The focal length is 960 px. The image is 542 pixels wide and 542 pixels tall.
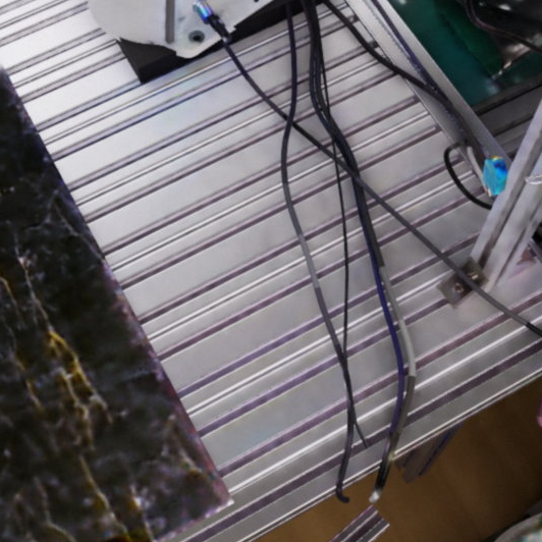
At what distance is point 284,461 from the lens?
835 millimetres

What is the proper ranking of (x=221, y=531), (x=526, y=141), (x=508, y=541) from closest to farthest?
(x=526, y=141), (x=221, y=531), (x=508, y=541)

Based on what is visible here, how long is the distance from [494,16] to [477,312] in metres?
0.305

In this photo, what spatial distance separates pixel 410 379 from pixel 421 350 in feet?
0.136

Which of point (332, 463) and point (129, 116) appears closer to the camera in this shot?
point (332, 463)

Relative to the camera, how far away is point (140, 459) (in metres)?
0.832

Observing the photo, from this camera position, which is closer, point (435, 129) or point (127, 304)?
point (127, 304)

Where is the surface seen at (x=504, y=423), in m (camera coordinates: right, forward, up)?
(0.388, 1.606, -0.252)

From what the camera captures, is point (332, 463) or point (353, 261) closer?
point (332, 463)

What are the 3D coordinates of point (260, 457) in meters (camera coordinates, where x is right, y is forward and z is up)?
(-0.009, 0.835, -0.162)

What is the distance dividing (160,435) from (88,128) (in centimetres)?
32.9

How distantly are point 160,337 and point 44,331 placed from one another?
0.108m

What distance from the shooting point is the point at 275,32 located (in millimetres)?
1019

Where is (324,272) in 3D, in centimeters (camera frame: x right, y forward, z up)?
(5.1, 91.6, -0.1)

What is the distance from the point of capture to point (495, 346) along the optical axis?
0.877 metres

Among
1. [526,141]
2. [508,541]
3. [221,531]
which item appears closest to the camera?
[526,141]

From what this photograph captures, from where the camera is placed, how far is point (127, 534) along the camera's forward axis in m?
0.807

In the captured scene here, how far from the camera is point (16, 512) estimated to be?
2.667 ft

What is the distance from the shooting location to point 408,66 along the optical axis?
1.001m

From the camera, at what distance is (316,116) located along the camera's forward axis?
3.201 feet

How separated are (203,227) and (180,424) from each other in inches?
7.66

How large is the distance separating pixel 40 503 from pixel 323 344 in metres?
0.284

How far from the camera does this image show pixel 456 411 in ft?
2.797
